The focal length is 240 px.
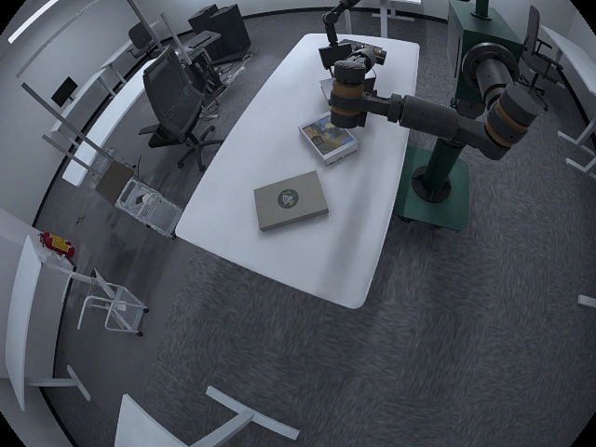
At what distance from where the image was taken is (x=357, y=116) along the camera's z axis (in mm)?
483

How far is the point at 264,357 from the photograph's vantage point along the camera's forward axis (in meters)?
1.329

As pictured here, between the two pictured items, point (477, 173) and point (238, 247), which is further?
point (477, 173)

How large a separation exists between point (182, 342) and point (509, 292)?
2276 mm

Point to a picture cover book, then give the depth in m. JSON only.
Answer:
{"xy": [335, 142], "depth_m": 0.872}

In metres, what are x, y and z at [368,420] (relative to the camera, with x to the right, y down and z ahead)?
(0.411, 1.150, 1.048)

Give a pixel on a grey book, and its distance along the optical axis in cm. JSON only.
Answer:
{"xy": [270, 200], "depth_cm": 84.7}

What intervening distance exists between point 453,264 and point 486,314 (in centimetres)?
40.1

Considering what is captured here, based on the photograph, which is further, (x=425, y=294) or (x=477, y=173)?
(x=477, y=173)

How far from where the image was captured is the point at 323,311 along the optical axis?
1.368 m

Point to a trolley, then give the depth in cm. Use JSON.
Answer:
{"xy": [139, 311], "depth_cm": 152.3}

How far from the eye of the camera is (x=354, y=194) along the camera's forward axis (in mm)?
826

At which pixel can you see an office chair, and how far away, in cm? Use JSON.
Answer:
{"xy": [173, 101], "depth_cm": 143.5}

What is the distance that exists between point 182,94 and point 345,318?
1.881 meters

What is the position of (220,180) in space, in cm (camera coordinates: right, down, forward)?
(-33.1, -18.4, 98.5)

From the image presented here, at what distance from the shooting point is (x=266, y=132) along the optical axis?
103.2cm

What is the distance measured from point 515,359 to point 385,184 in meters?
1.490

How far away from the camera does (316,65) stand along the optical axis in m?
1.176

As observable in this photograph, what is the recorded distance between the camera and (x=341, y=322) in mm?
1321

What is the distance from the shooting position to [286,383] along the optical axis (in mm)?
1240

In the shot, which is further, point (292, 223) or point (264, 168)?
point (264, 168)
